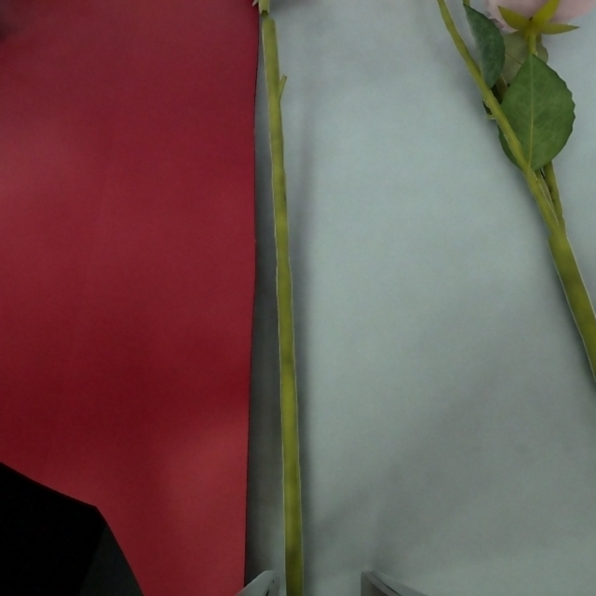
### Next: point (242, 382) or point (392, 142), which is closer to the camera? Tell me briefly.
That's point (242, 382).

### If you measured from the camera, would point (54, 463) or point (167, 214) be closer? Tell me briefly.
That's point (54, 463).

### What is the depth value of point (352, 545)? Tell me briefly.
Somewhere near 10.2 centimetres.

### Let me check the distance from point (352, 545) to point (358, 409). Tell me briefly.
~4.0 centimetres

